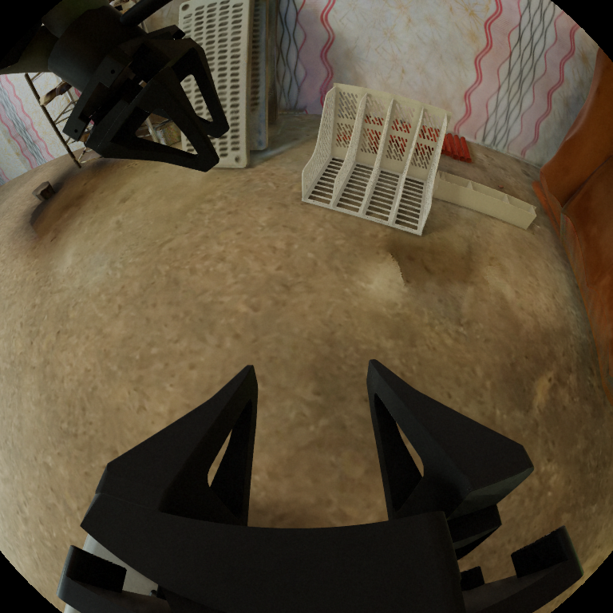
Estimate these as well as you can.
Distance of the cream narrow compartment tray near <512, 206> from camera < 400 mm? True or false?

false

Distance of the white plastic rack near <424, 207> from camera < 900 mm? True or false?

true

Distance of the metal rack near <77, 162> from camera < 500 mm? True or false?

false

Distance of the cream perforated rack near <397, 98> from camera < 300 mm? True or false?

false

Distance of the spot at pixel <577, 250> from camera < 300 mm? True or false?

false

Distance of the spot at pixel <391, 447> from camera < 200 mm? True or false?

true

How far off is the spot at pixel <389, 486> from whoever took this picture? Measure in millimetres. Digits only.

80

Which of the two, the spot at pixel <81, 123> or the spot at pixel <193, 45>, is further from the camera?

spot at pixel <193, 45>

